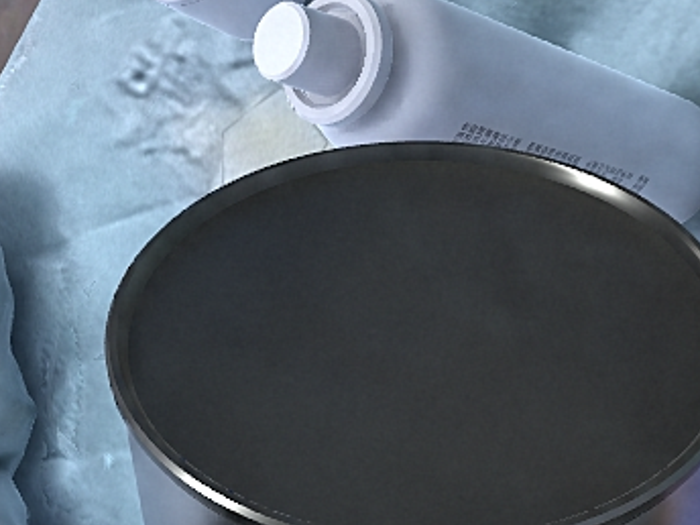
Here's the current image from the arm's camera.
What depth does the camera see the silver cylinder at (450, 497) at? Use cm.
Estimated at 14.4 centimetres.
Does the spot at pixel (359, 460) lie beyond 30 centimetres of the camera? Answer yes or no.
No.
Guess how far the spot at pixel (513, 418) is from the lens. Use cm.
Roughly 15.4 centimetres.
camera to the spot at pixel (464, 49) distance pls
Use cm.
It's 30.2 centimetres away.
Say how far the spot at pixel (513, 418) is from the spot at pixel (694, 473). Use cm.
Around 2.2 centimetres.
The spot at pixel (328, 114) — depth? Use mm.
I'd say 296 millimetres.
